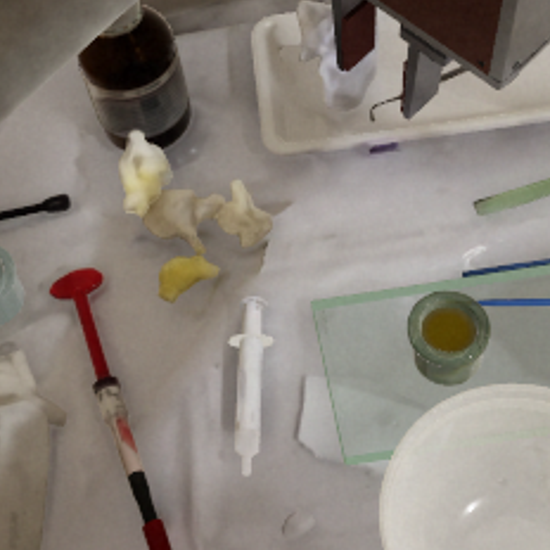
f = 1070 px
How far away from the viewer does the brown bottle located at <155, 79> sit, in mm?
Approx. 547 mm.
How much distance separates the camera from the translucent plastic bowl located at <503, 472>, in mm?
Approx. 475 mm.
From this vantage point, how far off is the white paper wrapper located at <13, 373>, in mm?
Approx. 532 mm.
